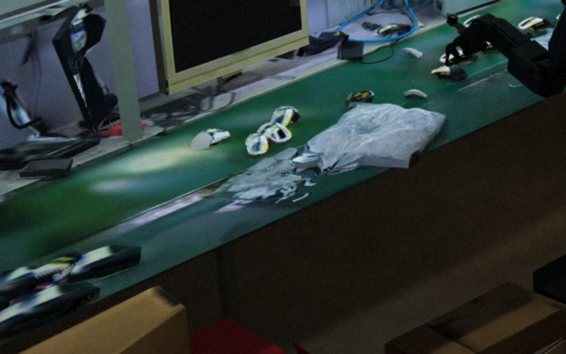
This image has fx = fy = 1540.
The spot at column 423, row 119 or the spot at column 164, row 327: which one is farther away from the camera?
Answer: the spot at column 423, row 119
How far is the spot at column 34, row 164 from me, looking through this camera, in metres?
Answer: about 4.51 m
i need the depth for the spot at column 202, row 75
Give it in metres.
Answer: about 4.83 m
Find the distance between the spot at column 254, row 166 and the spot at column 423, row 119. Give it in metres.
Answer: about 0.53 m
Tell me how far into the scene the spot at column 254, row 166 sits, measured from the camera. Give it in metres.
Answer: about 4.39 m
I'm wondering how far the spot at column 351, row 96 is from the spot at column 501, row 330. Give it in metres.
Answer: about 0.87 m
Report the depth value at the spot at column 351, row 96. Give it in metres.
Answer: about 4.75 m
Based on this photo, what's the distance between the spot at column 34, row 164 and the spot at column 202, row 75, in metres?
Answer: about 0.64 m
